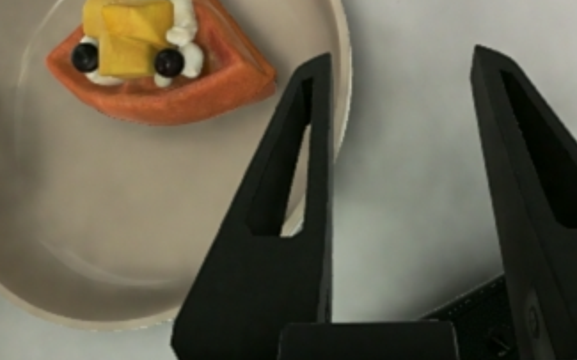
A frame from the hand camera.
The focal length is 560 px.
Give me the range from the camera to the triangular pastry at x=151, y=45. 233 mm
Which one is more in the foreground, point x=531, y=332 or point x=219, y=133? point x=531, y=332
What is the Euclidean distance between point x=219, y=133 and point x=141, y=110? 39 mm
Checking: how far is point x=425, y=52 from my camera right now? 244 mm
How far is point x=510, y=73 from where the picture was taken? 104 mm
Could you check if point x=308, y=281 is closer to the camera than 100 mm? yes
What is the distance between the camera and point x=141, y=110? 247 mm
